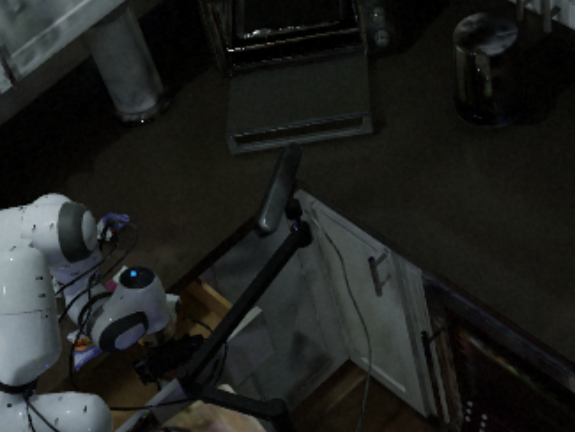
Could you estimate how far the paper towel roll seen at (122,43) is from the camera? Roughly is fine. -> Its depth is about 2.7 metres.
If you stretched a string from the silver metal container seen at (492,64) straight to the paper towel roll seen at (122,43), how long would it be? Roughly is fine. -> I get 0.8 metres.
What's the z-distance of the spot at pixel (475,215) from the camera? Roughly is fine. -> 2.5 metres or so.
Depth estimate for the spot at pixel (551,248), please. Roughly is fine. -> Around 2.4 metres.
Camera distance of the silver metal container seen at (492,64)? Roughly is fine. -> The depth is 2.5 metres.
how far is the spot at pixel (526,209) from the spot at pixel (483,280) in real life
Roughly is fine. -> They're about 0.2 metres apart.
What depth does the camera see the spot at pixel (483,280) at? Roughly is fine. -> 2.4 metres from the camera.
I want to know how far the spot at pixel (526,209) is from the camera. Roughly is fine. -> Depth: 2.5 metres.
